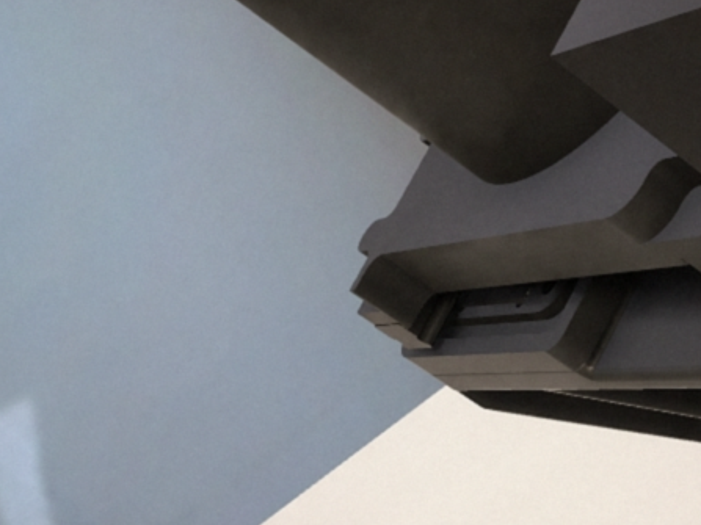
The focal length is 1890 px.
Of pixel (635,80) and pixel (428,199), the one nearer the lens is pixel (635,80).
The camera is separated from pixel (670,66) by 6.1 inches.
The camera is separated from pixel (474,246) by 9.7 inches.
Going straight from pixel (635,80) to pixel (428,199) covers 4.2 inches.
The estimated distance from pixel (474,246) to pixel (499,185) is 0.3 inches.
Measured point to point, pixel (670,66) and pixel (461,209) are 4.0 inches apart.
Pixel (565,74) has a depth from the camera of 8.9 inches.
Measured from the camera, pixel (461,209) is 10.0 inches away.
